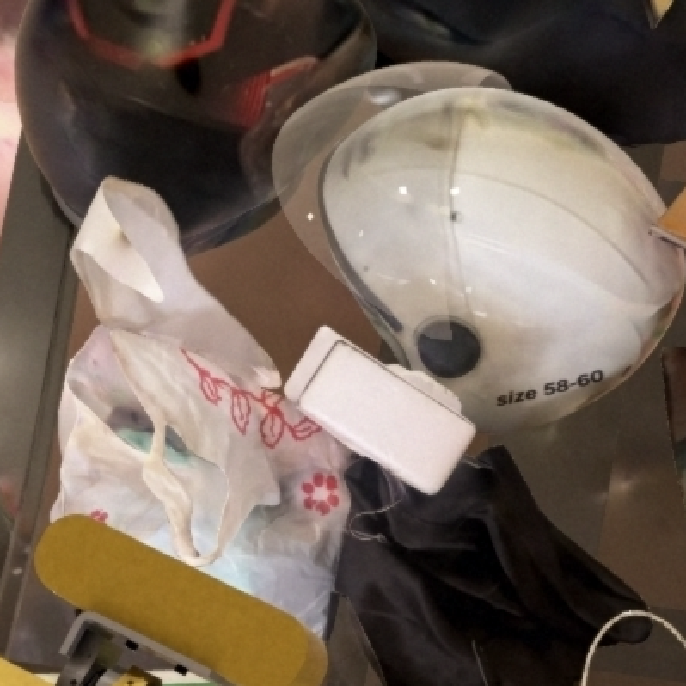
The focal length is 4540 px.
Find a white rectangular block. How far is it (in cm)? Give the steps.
Location: (403, 410)
Endpoints: (299, 361), (457, 465)
Size in pixels = √((457 - 299)² + (465 - 361)²) = 189 px
Actual size ≈ 13.8 cm
Distance from the camera = focal length · actual size / size in pixels = 4540 · 13.8 / 189 = 331.5 cm
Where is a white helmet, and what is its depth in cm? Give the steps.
Location: (396, 169)
Endpoints: (365, 74), (616, 386)
Size in pixels = √((616 - 365)² + (386 - 74)²) = 400 px
Actual size ≈ 29.8 cm
Distance from the camera = focal length · actual size / size in pixels = 4540 · 29.8 / 400 = 338.2 cm
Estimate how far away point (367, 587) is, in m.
3.224
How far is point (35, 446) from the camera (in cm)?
339.7
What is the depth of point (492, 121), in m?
3.332
